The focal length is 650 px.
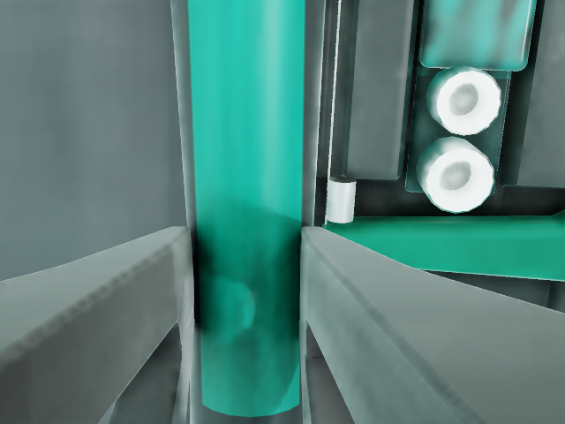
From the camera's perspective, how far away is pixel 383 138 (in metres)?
0.141

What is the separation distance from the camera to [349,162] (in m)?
0.143

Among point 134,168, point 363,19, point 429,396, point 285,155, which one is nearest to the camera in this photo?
point 429,396

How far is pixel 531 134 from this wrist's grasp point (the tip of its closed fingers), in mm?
79

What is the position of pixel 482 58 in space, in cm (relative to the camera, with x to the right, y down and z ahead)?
(4.1, -3.2, 13.6)

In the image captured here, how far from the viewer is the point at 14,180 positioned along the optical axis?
0.179 m

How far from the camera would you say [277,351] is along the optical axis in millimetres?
90

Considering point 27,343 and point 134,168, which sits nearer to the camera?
point 27,343

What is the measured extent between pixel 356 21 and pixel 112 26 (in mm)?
67

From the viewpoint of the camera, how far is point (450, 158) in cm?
13.5

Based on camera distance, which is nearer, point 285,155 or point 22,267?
point 285,155

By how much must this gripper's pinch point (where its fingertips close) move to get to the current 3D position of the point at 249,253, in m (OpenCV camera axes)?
(0.001, -0.003, -0.006)

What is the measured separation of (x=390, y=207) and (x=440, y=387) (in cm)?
12.8

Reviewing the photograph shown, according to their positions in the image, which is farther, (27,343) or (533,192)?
(533,192)

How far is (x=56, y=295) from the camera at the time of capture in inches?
1.71

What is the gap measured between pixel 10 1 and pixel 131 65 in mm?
34

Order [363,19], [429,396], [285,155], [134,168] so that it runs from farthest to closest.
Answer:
[134,168], [363,19], [285,155], [429,396]

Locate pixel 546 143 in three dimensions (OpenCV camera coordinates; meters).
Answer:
(0.056, -0.015, 0.140)

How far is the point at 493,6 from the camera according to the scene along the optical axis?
133 mm

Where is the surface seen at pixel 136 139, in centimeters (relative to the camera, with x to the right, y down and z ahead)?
(-3.9, -2.0, 17.4)

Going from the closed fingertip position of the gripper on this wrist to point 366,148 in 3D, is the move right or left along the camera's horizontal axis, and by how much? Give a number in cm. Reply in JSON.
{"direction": "right", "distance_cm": 2.3}

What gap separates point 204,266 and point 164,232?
0.011 m

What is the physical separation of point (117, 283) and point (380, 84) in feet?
0.326

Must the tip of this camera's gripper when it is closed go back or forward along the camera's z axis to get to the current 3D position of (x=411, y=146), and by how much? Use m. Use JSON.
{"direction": "forward", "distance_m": 0.055}

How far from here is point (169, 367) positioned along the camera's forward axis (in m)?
0.077

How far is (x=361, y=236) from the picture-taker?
0.147 meters
